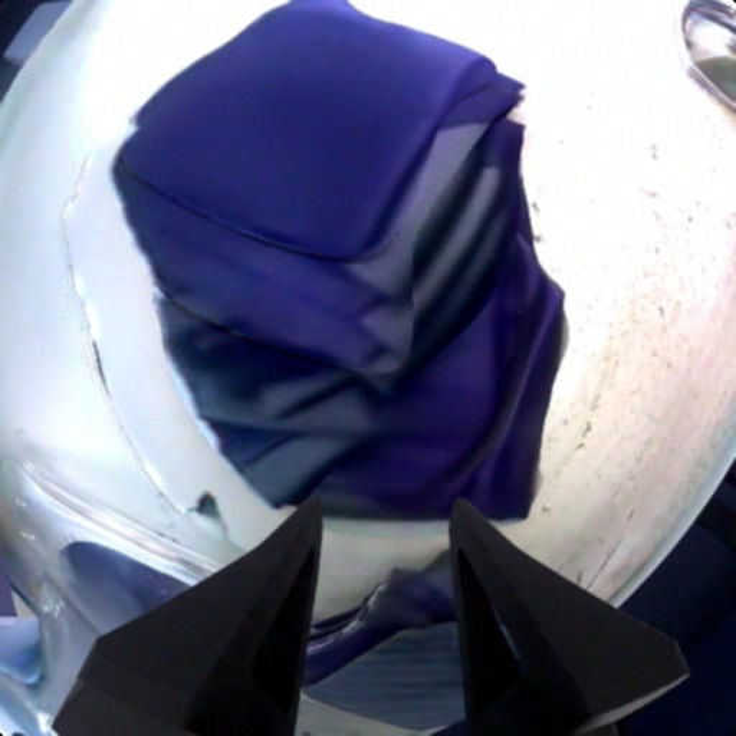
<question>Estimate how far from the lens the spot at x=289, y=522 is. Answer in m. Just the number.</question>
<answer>0.080</answer>
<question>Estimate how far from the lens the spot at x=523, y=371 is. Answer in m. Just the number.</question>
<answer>0.188</answer>
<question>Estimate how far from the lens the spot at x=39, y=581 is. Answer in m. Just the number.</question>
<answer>0.261</answer>
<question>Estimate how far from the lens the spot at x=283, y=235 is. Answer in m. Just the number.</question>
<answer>0.137</answer>
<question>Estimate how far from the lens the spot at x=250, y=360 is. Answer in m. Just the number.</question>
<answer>0.165</answer>
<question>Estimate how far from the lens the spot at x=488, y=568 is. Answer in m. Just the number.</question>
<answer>0.063</answer>
